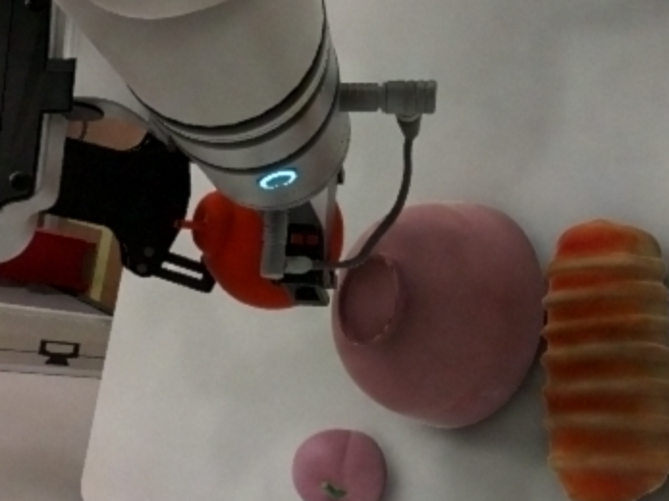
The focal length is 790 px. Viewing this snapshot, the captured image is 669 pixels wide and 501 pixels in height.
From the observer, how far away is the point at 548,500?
1.427 feet

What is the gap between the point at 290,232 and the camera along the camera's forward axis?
1.223 feet

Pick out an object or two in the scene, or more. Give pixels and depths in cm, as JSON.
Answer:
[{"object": "pink bowl", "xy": [481, 313], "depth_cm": 44.2}, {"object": "orange brown striped bread", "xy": [602, 286], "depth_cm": 38.7}, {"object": "pink toy peach", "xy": [349, 465], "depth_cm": 52.0}]

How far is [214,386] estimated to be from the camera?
73.4 centimetres

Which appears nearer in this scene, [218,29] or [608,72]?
[218,29]

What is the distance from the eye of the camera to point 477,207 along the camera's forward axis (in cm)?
49.5

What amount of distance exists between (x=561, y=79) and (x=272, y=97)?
32.6 centimetres

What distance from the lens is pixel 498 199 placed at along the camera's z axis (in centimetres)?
50.6

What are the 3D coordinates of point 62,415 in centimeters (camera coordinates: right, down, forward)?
(-44.9, 27.3, 128.2)

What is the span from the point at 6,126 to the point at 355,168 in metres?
0.41

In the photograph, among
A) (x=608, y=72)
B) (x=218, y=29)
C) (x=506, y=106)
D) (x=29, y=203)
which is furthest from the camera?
(x=506, y=106)

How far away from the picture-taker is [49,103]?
0.769ft

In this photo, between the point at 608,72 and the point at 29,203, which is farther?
the point at 608,72

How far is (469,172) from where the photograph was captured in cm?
53.0

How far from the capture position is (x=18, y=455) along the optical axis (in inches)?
40.81

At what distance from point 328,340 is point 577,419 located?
264mm

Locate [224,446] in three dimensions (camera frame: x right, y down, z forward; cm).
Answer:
(-10.0, 17.8, 70.4)

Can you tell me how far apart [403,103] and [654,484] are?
233 mm
